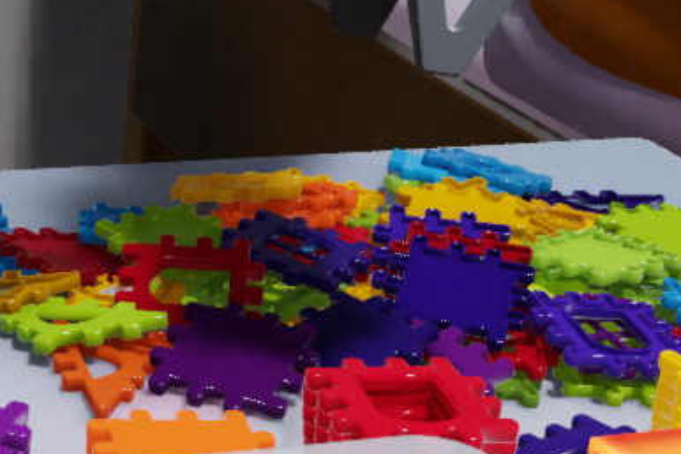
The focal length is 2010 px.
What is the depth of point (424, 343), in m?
0.712
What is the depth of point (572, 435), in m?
0.669
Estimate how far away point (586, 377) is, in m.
0.734
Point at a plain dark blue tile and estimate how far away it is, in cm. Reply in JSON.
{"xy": [471, 294], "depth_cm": 75.1}
